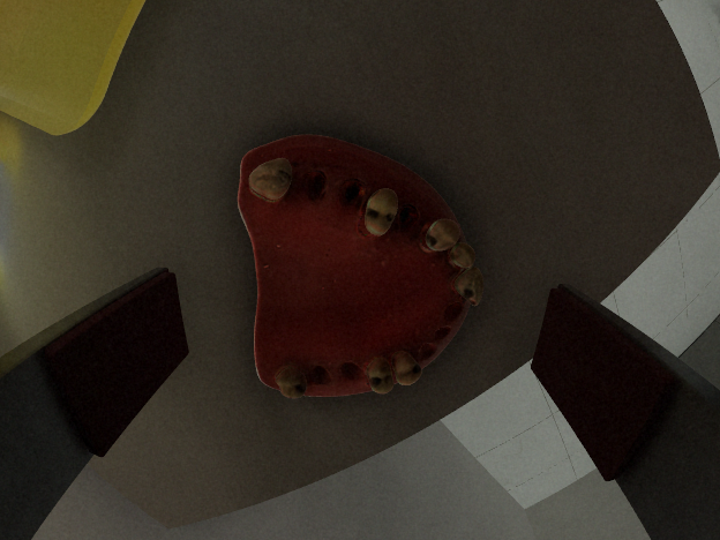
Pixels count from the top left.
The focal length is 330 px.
Input: Which is farther away in this picture, point (437, 4) or point (427, 380)? Return JSON.
Output: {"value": "point (427, 380)"}
Input: I need to know if point (505, 156) is closer than 50 mm to the camera. Return JSON.
Output: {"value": false}
Input: How far away from the viewer does point (602, 135) sit in millimeters? Return JSON.
Output: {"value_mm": 93}
Input: Point (268, 429): less than 190 mm from camera? Return JSON.
Output: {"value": true}
Input: From this vantage point, how far off is point (271, 20) in millimeters? Return JSON.
Output: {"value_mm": 85}
